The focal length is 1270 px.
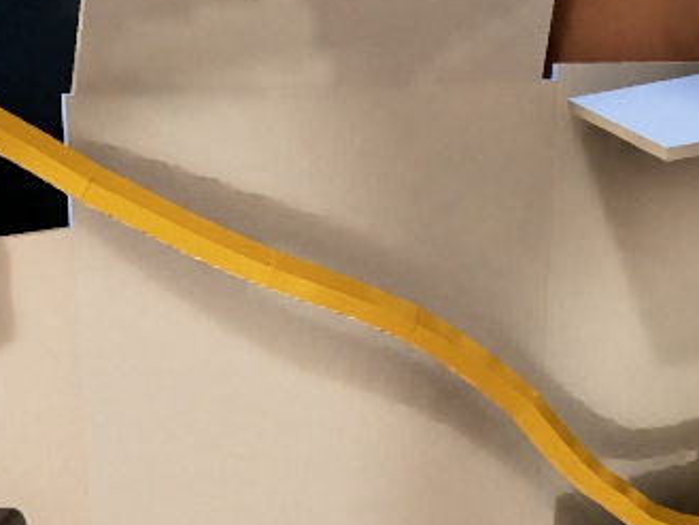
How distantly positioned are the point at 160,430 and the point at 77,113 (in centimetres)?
3.7

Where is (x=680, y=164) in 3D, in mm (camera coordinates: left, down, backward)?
(-44, -13, -166)

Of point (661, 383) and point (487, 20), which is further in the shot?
point (661, 383)

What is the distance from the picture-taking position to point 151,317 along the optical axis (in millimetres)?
143

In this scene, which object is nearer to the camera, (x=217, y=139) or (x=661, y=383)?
(x=217, y=139)

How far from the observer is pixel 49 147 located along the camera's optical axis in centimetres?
13.1

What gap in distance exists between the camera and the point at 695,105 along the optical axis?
0.491 ft

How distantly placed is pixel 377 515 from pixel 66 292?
50 millimetres

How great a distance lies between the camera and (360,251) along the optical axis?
15.2cm

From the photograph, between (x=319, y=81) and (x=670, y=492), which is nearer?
(x=319, y=81)

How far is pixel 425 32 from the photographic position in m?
0.148

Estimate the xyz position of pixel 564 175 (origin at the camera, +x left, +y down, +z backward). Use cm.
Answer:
(-2.7, -1.1, -16.1)

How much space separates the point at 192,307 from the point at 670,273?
0.066 meters

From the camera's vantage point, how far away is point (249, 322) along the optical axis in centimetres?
14.8

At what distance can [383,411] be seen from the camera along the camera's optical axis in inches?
6.20

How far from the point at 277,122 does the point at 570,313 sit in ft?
0.160

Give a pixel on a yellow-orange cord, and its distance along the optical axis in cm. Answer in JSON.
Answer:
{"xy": [66, 168], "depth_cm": 13.1}

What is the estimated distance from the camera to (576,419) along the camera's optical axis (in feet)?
0.558
